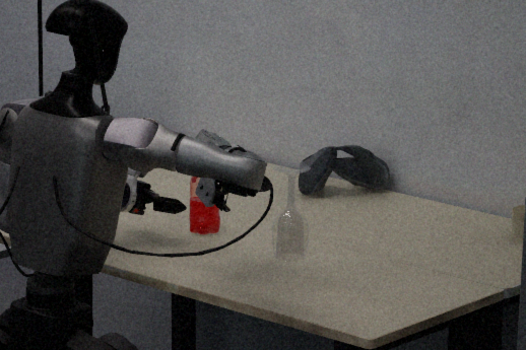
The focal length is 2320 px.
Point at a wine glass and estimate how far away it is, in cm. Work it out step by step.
Pixel: (292, 245)
Edge pixels: (290, 261), (292, 163)
Apparent span = √((292 - 290)² + (261 - 163)²) = 98 px
True span ≈ 18.4 cm
Depth = focal length · true span / apparent span = 2320 · 18.4 / 98 = 435.6 cm
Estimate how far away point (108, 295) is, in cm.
553.6
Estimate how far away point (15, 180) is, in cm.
405.6
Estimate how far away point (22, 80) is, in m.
5.602
